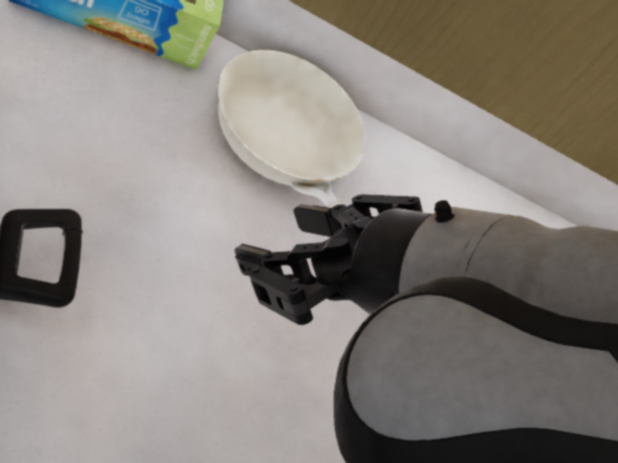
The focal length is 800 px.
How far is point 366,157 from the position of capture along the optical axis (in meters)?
0.900

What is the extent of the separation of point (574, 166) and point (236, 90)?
0.409 m

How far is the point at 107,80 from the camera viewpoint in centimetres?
78.5

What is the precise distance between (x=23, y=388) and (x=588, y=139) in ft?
1.412

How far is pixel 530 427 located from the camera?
29.4cm

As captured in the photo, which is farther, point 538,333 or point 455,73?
point 455,73

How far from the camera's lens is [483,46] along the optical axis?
1.426ft

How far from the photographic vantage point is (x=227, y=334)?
0.696 meters

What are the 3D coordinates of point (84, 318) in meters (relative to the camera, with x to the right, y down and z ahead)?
(-0.180, 0.070, 0.643)

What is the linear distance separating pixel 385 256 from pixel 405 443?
7.50 inches

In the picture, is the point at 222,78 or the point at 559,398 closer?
the point at 559,398

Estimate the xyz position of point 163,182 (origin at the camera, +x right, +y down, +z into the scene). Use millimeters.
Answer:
(-136, -46, 750)

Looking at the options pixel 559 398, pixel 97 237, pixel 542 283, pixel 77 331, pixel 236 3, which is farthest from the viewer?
pixel 236 3

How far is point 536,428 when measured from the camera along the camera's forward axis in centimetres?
29.3

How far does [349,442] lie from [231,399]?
34.0 cm

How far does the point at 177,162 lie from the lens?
77.1 centimetres

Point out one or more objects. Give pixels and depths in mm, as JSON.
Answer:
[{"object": "small white frying pan", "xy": [264, 117], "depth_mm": 853}]

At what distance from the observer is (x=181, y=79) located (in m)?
0.831
